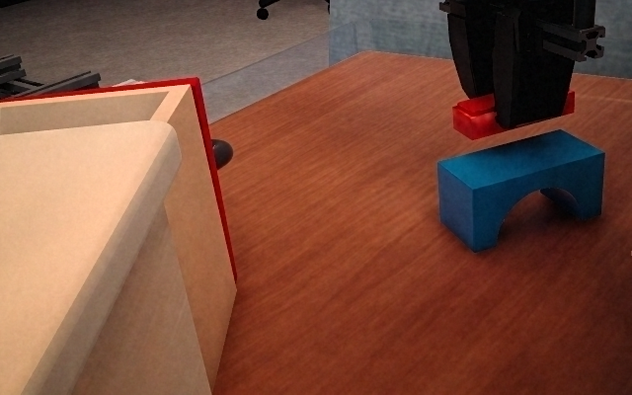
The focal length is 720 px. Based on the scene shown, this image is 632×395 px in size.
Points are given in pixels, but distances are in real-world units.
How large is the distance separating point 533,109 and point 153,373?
19.4 cm

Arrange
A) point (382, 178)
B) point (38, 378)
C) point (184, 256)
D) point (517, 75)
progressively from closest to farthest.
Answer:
point (38, 378) < point (184, 256) < point (517, 75) < point (382, 178)

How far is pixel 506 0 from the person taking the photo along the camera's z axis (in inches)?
11.07

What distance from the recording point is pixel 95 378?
11.5 cm

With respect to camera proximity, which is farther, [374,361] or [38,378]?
[374,361]

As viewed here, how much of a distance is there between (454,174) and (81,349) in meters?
0.205

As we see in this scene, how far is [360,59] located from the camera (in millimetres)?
531

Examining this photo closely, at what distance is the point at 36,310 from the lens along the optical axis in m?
0.096

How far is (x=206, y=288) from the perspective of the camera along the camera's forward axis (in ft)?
0.771

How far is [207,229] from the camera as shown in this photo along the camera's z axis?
0.801 feet

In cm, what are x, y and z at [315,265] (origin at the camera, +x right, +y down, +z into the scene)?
(0.0, 2.7, 29.0)

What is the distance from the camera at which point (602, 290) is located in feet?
0.826

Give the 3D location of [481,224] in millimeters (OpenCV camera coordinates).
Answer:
(64, 10, 277)

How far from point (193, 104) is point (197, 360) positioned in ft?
0.326

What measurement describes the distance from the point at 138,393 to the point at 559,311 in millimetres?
161

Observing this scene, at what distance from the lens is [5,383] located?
8.3cm

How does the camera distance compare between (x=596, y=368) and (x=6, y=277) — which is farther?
(x=596, y=368)
